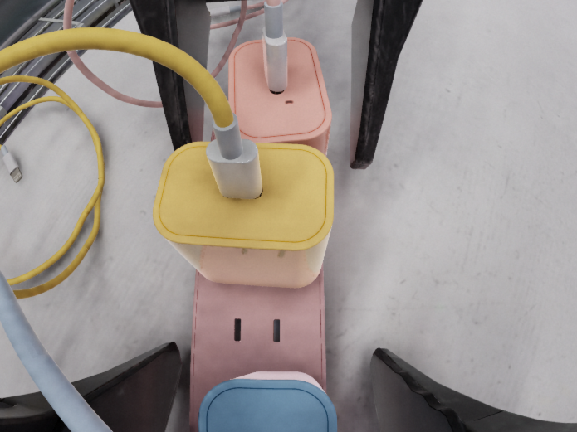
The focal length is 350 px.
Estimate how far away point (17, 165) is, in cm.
16.3
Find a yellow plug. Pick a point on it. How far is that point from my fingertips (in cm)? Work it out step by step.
Where the fingertips would meet: at (273, 346), depth ≈ 11.4 cm
Yellow plug: at (222, 237), depth ≈ 7.6 cm
Forward = object depth − fingertip depth = 7.6 − 11.4 = -3.8 cm
Right of the fingertips ≈ -0.8 cm
Down from the fingertips ≈ -4.2 cm
Distance = √(forward² + right² + down²) = √((-3.8)² + (-0.8)² + (-4.2)²) = 5.7 cm
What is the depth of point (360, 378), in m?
0.12
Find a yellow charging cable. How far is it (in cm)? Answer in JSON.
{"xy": [121, 44], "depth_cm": 4.1}
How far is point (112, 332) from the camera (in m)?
0.13
